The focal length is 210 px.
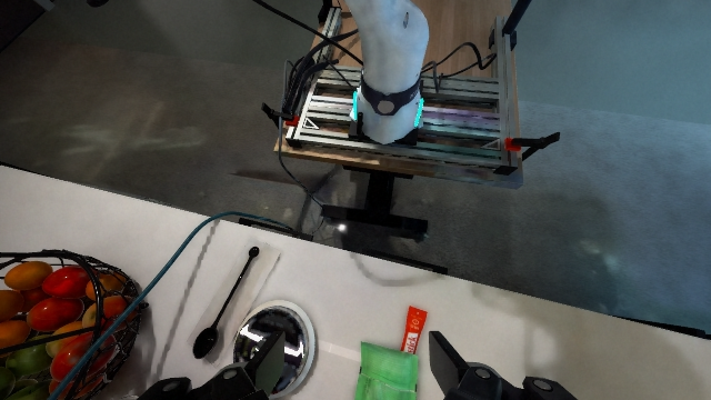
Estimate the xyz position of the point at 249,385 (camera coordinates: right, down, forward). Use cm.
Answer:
(-3.9, 6.8, 7.8)

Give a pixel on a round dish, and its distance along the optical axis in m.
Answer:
(306,319), 0.396 m

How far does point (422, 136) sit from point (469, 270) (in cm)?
98.9

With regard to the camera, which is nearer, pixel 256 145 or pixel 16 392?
pixel 16 392

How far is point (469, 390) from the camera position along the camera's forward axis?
0.246 ft

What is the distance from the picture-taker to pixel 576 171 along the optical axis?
1373 millimetres

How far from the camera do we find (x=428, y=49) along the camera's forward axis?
2.237 ft

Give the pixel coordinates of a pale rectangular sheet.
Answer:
(243,303)

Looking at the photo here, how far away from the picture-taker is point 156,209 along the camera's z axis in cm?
51.3

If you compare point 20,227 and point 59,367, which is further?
point 20,227

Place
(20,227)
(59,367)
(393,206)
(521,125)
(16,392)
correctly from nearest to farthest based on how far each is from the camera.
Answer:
(59,367)
(16,392)
(20,227)
(393,206)
(521,125)

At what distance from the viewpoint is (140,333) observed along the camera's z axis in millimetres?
421

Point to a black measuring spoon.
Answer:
(210,342)

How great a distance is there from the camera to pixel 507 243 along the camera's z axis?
4.101ft

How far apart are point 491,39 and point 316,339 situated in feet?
3.081

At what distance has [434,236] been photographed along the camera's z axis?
1292 mm

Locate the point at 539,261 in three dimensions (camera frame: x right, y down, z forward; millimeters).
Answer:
(1046, 351, 1206)

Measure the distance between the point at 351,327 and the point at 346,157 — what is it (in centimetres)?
39.3

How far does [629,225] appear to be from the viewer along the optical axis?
124.2 cm

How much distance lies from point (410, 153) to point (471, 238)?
1.003 m
